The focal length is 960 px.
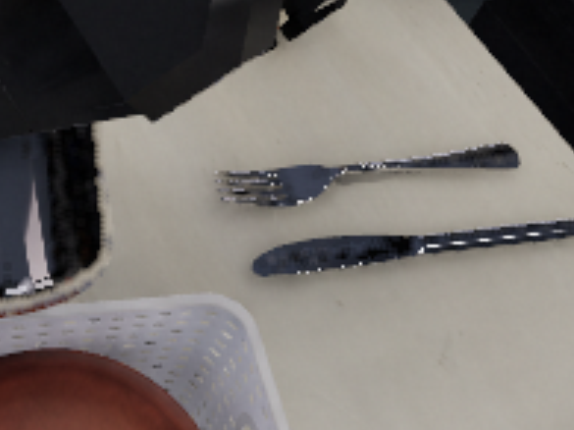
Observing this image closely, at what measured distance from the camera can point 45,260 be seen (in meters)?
0.247

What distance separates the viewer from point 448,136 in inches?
23.84

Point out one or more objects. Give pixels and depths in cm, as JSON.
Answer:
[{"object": "silver metal cutlery", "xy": [298, 263], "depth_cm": 51.5}, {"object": "silver fork", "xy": [298, 192], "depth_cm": 54.2}]

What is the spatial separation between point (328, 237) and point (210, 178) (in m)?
0.072

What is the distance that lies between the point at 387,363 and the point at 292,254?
0.073 meters

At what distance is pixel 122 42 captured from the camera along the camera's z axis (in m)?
0.154

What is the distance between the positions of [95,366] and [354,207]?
8.44 inches

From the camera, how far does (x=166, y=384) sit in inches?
17.35

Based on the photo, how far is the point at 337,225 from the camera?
0.543 metres

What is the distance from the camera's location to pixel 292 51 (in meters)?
0.605

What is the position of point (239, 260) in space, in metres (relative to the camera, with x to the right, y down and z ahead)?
(-0.026, 0.024, 0.510)

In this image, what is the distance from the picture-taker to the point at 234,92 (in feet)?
1.877

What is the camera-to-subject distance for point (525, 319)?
0.548m

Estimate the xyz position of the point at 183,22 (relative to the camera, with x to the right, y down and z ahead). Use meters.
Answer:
(-0.016, -0.031, 0.151)
